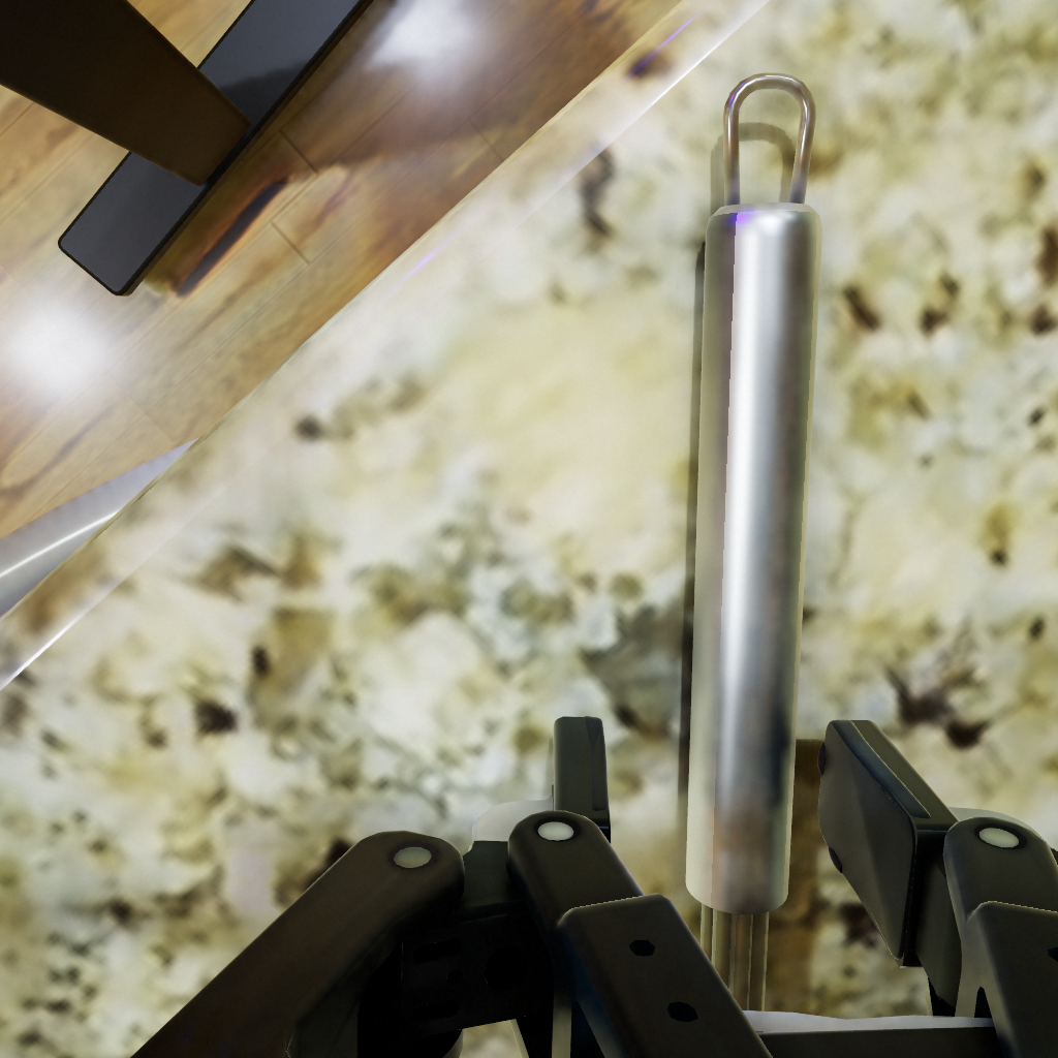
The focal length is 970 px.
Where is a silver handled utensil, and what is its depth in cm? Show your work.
Pixel: (760, 662)
Endpoints: (696, 538), (805, 544)
Apparent size = sqrt((805 - 696)^2 + (544 - 538)^2) = 109 px
Real size ≈ 1.8 cm
Distance = focal length * real size / apparent size = 970 * 1.8 / 109 = 16.0 cm
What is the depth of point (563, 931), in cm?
9.7
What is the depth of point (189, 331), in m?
1.013
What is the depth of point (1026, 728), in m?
0.187
